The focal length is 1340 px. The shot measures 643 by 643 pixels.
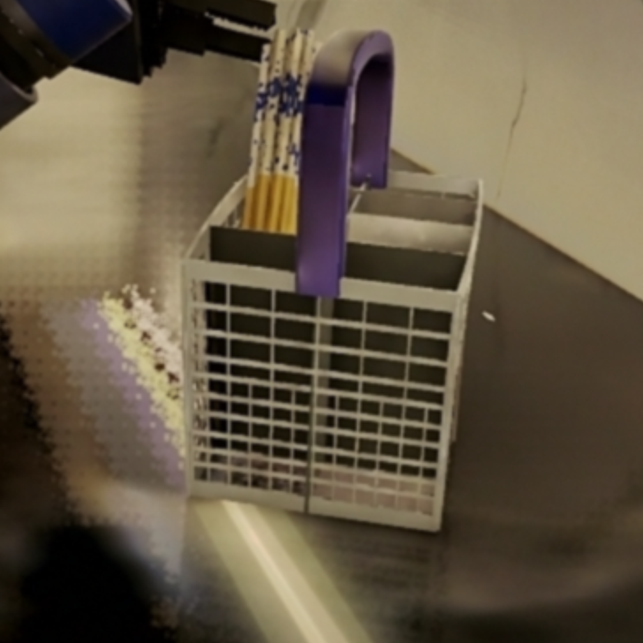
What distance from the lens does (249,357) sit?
0.705m

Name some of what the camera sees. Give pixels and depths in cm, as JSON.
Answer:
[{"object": "grey cutlery basket", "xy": [324, 373], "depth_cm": 63.8}]

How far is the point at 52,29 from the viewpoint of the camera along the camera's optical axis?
49.5cm

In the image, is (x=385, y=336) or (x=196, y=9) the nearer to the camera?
(x=385, y=336)

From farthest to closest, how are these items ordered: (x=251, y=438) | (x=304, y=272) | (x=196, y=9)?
(x=196, y=9) → (x=251, y=438) → (x=304, y=272)

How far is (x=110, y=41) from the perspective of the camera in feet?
2.659

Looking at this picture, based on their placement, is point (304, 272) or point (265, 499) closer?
point (304, 272)

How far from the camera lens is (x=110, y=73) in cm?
85.3

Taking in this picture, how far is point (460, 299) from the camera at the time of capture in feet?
1.991

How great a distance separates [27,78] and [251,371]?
241 millimetres

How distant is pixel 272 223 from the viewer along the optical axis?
2.463 ft

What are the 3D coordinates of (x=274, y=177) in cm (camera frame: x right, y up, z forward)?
(-2.7, 8.2, 75.8)

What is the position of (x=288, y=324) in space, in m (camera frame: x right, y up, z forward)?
(-0.017, -0.001, 0.694)

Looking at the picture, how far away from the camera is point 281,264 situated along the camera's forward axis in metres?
0.683

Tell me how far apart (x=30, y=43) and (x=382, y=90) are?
1.069ft

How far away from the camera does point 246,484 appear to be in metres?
0.688

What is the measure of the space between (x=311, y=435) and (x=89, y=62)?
325mm

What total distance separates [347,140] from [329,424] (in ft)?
0.570
